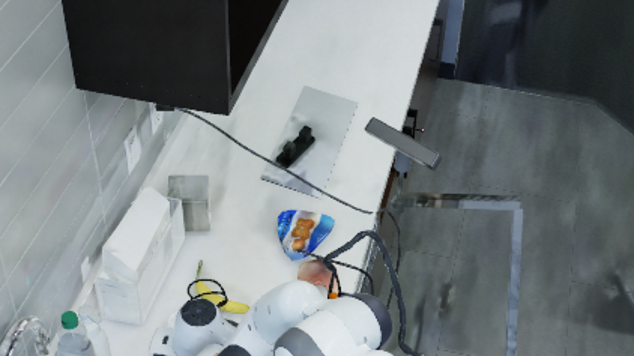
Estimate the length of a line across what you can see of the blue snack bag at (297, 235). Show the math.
Real span ≈ 13.5 cm
Opposite edges: (278, 235), (329, 235)
Span in pixels = 329 - 278 = 51 px
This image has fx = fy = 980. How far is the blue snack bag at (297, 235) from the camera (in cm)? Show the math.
Distance from the camera = focal length × real span / span in pixels = 980 × 13.5 / 51 = 259.4 cm
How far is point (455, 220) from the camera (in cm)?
404.9
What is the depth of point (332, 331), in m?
1.628
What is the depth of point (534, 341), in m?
3.618
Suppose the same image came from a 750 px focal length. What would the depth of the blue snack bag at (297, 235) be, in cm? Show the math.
Distance from the camera = focal length × real span / span in pixels = 750 × 13.5 / 51 = 198.5 cm
